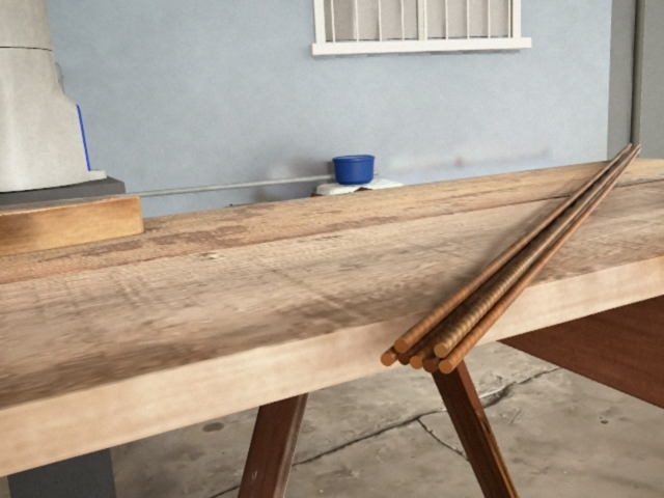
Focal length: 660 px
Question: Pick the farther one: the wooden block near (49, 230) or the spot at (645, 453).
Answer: spot at (645, 453)

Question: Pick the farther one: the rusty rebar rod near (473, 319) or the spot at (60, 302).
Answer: spot at (60, 302)

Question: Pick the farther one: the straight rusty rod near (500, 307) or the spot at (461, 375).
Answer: spot at (461, 375)

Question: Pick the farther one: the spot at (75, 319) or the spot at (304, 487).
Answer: spot at (304, 487)

